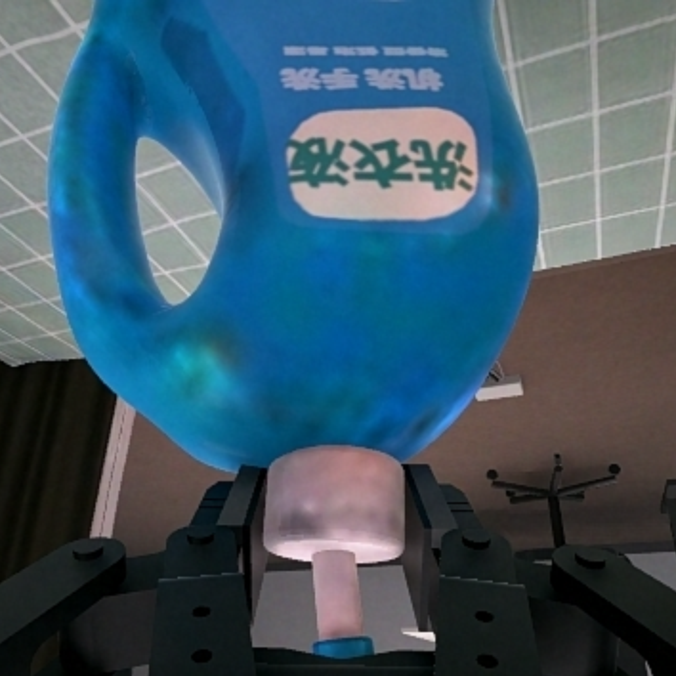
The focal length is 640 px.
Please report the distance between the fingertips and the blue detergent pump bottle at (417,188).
About 7.7 cm.

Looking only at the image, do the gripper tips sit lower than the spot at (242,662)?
No.

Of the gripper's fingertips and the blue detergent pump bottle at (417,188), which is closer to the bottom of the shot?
The gripper's fingertips.

